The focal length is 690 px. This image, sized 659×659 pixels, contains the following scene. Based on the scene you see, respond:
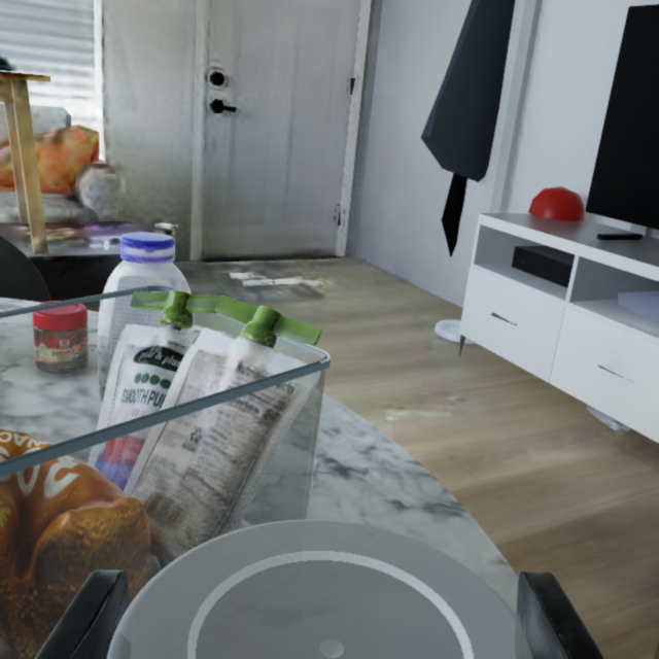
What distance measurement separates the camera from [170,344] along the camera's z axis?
0.39 metres

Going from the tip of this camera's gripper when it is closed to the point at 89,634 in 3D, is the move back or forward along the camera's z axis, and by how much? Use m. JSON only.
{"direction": "back", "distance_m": 0.036}

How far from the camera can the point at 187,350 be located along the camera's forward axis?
0.38m

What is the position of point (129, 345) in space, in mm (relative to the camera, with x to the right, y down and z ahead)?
(-119, 9, 409)

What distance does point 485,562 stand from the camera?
0.40m

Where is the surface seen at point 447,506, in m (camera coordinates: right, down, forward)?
(0.078, 0.117, 0.454)

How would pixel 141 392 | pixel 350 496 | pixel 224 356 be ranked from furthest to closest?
pixel 350 496
pixel 141 392
pixel 224 356

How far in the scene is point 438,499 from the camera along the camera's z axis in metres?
0.46

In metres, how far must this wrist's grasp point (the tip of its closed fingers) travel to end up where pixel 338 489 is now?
0.31

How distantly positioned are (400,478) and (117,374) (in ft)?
0.67

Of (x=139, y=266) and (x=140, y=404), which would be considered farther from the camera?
(x=139, y=266)

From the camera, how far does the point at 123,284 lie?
0.50 meters

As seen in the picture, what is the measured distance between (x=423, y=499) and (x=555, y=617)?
0.34m

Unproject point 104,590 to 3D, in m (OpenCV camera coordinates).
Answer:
(-0.044, 0.051, 0.135)

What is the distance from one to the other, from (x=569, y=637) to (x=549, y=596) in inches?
0.49

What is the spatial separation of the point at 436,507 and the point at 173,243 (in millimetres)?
266

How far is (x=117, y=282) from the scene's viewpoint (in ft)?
1.65

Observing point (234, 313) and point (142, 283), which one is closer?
point (234, 313)

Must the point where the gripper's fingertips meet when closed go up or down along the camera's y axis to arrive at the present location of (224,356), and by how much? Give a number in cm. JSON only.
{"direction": "up", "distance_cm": 4.3}

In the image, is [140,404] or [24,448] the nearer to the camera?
[24,448]

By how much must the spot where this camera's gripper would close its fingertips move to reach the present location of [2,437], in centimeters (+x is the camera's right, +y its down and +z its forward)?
(-14.0, -1.1, 14.0)

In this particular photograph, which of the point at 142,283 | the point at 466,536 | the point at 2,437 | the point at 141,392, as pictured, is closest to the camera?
the point at 2,437

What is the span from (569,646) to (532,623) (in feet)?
0.06

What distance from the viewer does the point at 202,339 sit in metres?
0.38

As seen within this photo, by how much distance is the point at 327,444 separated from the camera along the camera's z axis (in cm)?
51.9

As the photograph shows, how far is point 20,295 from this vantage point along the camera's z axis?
0.90m

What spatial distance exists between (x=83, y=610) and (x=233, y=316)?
248 millimetres
